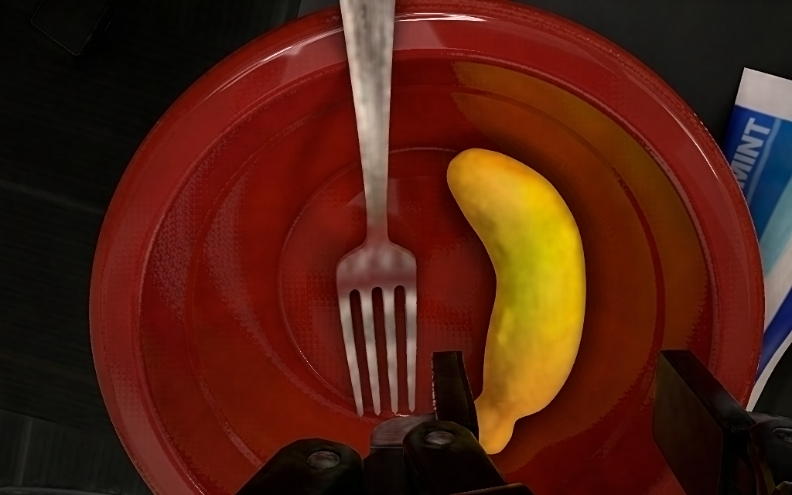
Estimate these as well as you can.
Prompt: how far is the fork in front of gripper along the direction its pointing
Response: 21 millimeters

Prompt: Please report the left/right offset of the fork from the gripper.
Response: 43 millimeters left

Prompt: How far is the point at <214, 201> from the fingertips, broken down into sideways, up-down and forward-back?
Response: 86 millimeters left / 35 millimeters up / 39 millimeters forward

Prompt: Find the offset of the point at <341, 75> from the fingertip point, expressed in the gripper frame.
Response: 50 millimeters left / 68 millimeters up / 25 millimeters forward

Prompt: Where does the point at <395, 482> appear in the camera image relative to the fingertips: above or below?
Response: below

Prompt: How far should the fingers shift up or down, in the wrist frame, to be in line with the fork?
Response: 67 millimeters up

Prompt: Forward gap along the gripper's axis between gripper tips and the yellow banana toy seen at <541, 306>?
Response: 48 millimeters

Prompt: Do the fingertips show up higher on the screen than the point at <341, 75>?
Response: no

